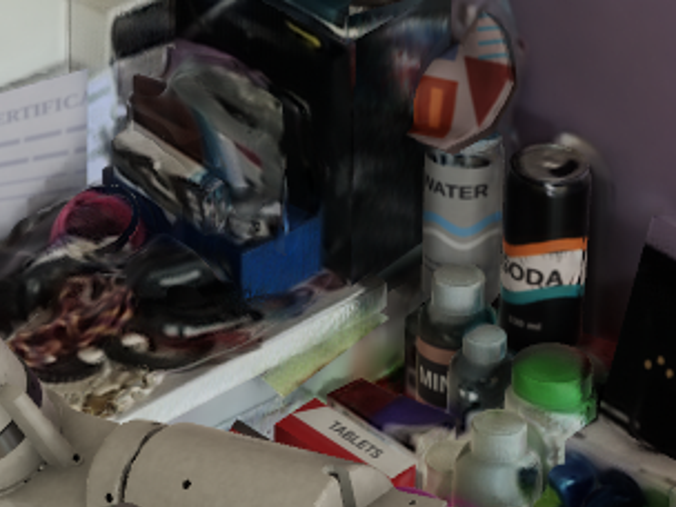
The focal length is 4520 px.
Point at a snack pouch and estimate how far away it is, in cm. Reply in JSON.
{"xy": [483, 76], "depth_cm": 317.2}
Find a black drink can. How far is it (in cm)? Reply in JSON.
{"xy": [545, 239], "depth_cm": 312.9}
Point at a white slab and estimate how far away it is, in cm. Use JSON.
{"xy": [234, 368], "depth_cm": 311.9}
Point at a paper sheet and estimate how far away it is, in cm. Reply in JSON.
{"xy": [25, 165], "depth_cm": 320.2}
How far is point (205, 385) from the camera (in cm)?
310.5
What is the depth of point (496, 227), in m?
3.211
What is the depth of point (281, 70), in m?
3.146
